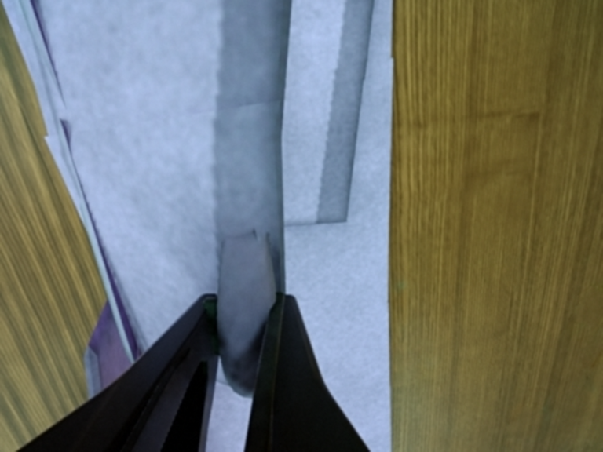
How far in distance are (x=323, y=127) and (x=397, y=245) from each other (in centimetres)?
9.4

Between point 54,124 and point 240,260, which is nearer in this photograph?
point 240,260

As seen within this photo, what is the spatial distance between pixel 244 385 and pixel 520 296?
0.263 metres

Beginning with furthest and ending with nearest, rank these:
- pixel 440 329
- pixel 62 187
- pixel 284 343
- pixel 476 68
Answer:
pixel 440 329
pixel 476 68
pixel 62 187
pixel 284 343

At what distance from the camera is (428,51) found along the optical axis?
19.0 cm

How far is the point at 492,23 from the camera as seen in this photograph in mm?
192

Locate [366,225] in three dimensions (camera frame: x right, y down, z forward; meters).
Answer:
(0.037, 0.000, 0.208)

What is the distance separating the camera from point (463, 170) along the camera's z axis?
0.221m

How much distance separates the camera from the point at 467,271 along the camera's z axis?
25.1 centimetres

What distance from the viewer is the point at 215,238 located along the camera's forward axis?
0.084m

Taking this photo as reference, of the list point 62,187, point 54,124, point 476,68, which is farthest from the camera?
point 476,68

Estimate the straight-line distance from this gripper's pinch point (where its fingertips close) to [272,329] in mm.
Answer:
26

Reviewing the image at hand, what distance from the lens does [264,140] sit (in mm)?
77

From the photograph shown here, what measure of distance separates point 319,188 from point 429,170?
7.3cm

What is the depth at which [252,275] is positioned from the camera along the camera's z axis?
0.244 ft

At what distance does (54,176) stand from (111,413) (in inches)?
6.32

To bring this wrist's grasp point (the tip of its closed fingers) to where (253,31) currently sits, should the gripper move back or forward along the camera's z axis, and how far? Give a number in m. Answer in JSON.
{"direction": "back", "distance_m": 0.017}

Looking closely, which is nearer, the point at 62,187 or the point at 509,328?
the point at 62,187

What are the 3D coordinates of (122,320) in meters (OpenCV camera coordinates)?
(-0.058, 0.031, 0.117)

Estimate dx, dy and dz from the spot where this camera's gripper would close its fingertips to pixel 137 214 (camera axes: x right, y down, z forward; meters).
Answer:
(-0.032, -0.024, 0.006)

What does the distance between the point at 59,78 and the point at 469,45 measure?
0.630 ft

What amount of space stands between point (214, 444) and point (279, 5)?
0.267 meters

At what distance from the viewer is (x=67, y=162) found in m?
0.098

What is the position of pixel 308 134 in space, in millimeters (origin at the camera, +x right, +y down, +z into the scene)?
(3, -45, 177)

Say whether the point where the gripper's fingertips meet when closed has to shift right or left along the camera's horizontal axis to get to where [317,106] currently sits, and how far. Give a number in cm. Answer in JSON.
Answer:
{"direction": "right", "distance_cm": 2.0}

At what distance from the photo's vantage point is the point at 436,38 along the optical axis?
188 mm

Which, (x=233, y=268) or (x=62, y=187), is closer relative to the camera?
(x=233, y=268)
